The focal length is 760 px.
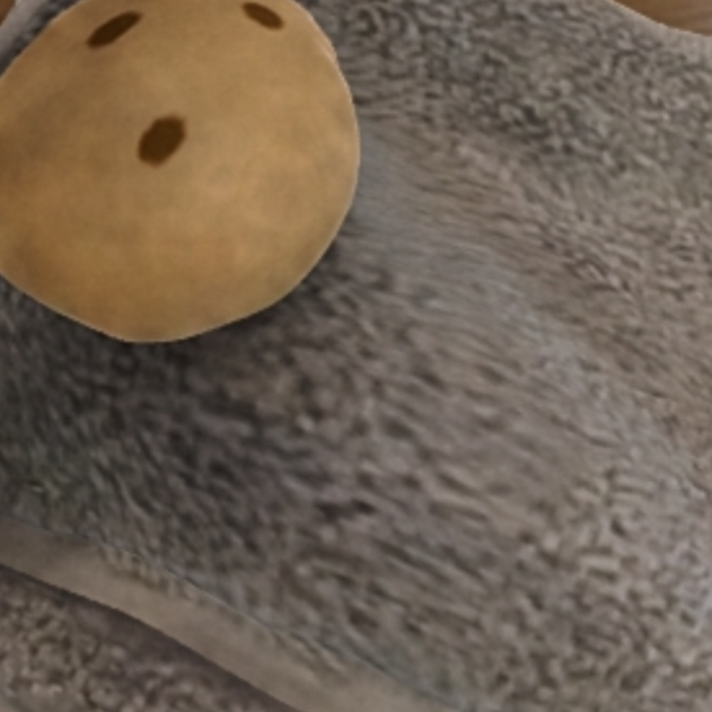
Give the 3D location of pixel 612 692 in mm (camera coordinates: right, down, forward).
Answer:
(33, 42, 87)

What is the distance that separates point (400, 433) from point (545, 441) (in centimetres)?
1.9

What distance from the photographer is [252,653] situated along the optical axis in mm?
97

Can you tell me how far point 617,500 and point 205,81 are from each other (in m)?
0.070

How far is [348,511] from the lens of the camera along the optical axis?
0.284 feet

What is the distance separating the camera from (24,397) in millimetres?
96

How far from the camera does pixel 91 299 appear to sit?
74mm

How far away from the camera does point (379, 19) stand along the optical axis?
11.9 centimetres

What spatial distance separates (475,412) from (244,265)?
35mm

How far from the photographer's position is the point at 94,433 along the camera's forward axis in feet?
0.304

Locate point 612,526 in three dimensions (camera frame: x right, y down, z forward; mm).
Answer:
(32, 21, 91)

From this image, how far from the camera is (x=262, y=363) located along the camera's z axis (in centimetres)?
8.9

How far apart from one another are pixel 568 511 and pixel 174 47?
69 mm

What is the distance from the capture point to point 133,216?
0.224 ft
